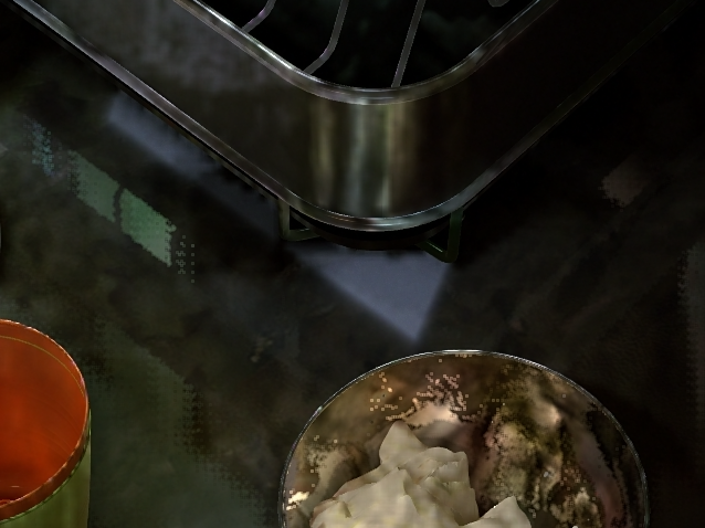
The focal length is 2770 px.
The point at <103, 188> is how far from the camera (centimeters)? roughly 106.7 centimetres
Determine whether the point at <622, 265> is located at a distance greater than 240 centimetres from the camera. no
Along the viewing direction, how far away is the point at <664, 123> (centimeters)? roughly 108.1 centimetres
If I'm looking through this camera, how far away is the point at <413, 206> (centimeters)? roughly 97.9 centimetres
Distance from the point at <413, 206> to the point at <664, 123> (centimeters)? roughly 14.8 centimetres
